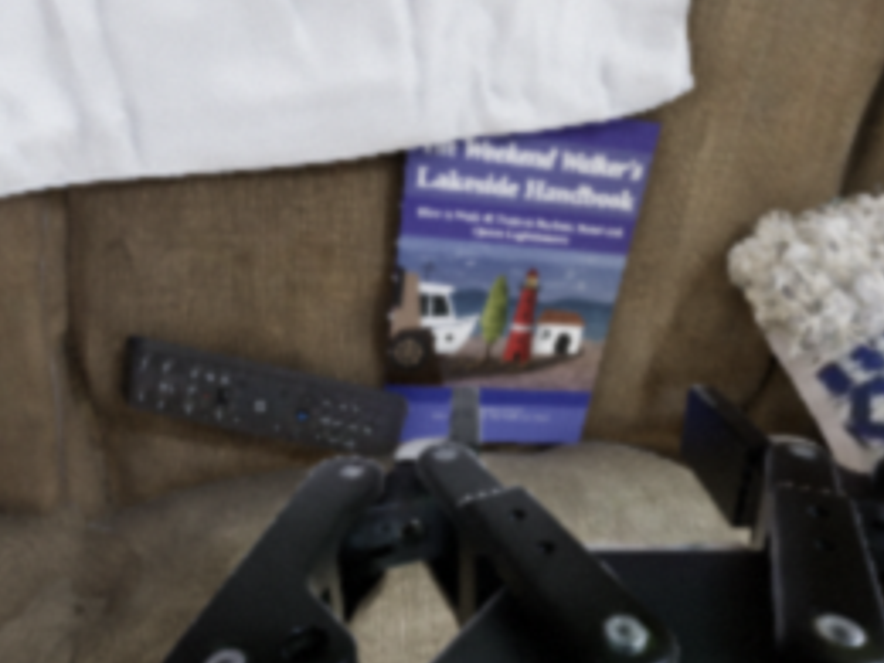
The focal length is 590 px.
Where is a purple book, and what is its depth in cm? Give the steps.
Location: (460, 297)
Endpoints: (505, 441), (533, 129)
Size in pixels = √((533 - 505)² + (441 - 129)²) = 313 px
Actual size ≈ 21.5 cm
Distance from the camera = focal length · actual size / size in pixels = 590 · 21.5 / 313 = 40.5 cm
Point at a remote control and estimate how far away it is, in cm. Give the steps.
Location: (205, 385)
Endpoints: (122, 369), (401, 428)
Size in pixels = √((401 - 122)² + (428 - 369)²) = 285 px
Actual size ≈ 17.6 cm
Distance from the camera = focal length · actual size / size in pixels = 590 · 17.6 / 285 = 36.4 cm
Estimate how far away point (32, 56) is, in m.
0.306
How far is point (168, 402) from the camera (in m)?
0.374
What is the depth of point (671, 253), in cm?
41.3
